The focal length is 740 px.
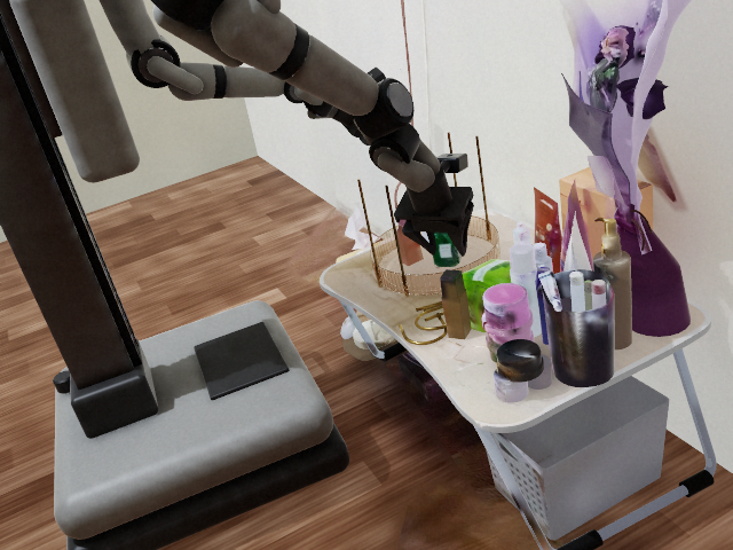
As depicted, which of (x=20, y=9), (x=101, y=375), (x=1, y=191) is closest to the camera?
(x=20, y=9)

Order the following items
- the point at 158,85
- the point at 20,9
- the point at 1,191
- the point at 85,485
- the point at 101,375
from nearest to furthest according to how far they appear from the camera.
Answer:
the point at 20,9
the point at 1,191
the point at 85,485
the point at 101,375
the point at 158,85

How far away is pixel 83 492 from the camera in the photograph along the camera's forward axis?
3.823 ft

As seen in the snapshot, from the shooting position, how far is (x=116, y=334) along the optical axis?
1.251 metres

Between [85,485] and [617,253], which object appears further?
[85,485]

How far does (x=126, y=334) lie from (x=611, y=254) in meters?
0.803

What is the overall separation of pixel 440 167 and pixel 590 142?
0.212 m

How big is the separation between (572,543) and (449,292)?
1.382 feet

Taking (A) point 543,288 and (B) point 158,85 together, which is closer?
(A) point 543,288

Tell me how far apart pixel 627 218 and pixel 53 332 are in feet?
3.022

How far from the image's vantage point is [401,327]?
1235 mm

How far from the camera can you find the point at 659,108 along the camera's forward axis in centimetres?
94.6

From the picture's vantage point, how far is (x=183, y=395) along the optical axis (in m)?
1.342

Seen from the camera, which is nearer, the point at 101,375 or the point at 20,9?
the point at 20,9

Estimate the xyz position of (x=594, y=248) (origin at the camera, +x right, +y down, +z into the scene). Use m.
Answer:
(0.370, -0.044, 1.189)

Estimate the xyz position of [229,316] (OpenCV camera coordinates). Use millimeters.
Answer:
(-292, 89, 1567)

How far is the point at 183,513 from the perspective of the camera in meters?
1.214

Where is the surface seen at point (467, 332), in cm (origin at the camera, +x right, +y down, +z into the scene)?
(16.3, 9.3, 118.5)

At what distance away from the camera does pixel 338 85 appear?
2.862 feet

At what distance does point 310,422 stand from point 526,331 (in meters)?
0.403

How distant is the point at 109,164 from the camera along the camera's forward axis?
1.106m

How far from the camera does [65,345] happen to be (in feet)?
4.026

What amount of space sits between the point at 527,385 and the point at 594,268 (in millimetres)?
191
